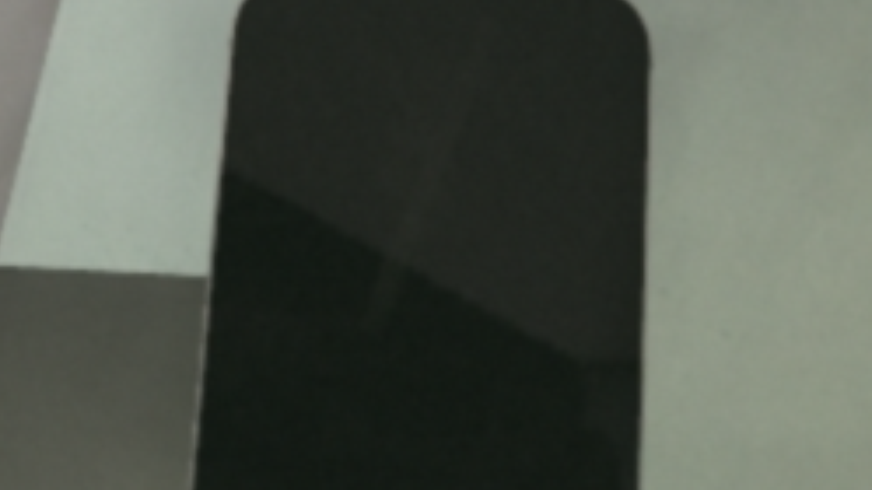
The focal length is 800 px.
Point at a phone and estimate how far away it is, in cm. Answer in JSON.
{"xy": [453, 341], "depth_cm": 12.8}
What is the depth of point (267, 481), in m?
0.126
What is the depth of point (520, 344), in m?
0.128
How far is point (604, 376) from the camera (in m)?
0.127
